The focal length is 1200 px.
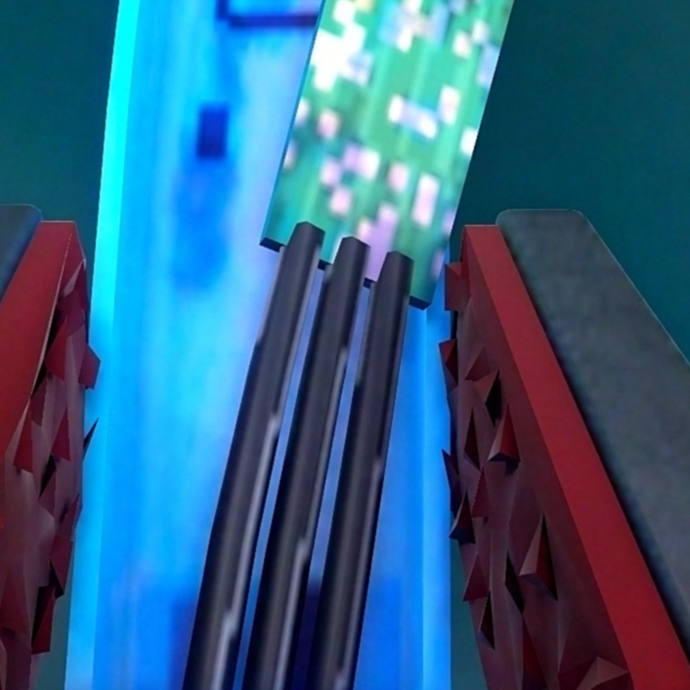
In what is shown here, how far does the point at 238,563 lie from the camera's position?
62 millimetres

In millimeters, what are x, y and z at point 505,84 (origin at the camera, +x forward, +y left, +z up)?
(145, -19, 31)

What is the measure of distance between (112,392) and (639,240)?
79 mm

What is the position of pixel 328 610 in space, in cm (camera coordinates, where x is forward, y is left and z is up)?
(6.3, 0.1, -1.4)

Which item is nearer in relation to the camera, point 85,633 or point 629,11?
point 85,633

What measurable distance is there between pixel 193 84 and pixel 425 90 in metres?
0.024

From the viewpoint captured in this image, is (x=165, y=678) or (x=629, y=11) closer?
(x=165, y=678)

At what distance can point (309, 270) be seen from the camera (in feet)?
0.234

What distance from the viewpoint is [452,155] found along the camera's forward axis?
3.10 inches

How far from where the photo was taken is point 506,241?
0.069 metres

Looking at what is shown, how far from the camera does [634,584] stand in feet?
0.136

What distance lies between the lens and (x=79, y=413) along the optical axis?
0.070m

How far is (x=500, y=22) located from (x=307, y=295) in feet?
0.089

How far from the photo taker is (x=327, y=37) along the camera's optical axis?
3.08 inches

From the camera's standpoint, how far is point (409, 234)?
0.076 m

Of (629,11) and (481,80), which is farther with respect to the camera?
(629,11)

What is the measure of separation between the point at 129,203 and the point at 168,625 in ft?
0.095

